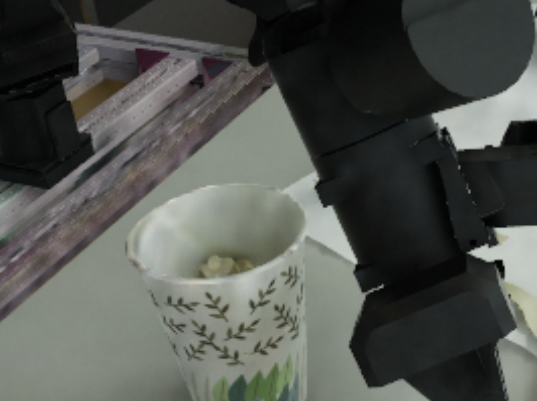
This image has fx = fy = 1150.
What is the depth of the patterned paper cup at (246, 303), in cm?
58.3
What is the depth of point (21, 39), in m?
0.818
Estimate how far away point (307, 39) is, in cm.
48.0
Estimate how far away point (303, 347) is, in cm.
61.1
